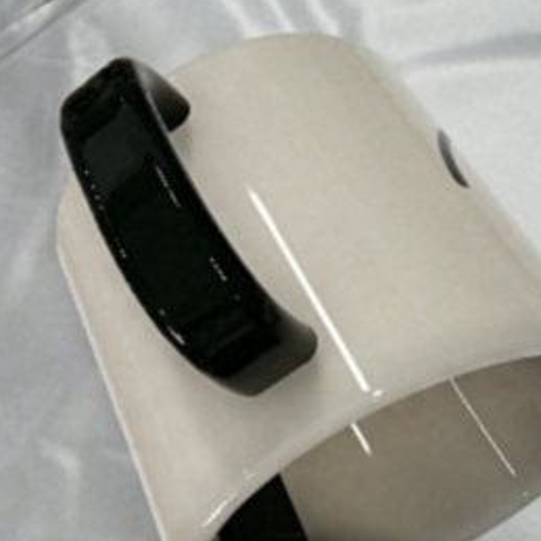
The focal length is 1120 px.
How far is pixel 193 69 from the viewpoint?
8.82 inches

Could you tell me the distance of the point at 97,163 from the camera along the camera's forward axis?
0.582 feet

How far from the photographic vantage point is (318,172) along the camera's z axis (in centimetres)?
20.5

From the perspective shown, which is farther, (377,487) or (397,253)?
(377,487)

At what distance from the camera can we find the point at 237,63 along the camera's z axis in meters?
0.223

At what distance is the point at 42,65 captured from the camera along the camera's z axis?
2.094 feet

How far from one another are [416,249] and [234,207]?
0.034 metres

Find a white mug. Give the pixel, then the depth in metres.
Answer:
[289, 260], 0.195 metres

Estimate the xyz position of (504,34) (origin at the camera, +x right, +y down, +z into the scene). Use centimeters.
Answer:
(11.1, -11.2, 56.0)

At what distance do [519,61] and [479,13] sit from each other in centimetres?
3.6

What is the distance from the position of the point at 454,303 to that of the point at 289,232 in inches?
1.23

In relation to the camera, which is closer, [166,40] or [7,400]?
[7,400]

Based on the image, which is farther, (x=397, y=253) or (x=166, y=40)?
(x=166, y=40)

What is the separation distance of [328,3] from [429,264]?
16.74 inches

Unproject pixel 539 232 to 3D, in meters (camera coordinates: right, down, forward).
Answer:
(0.119, -0.016, 0.516)

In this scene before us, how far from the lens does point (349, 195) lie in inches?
7.94

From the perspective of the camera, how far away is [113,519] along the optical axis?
1.710ft

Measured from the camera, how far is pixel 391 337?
7.18 inches
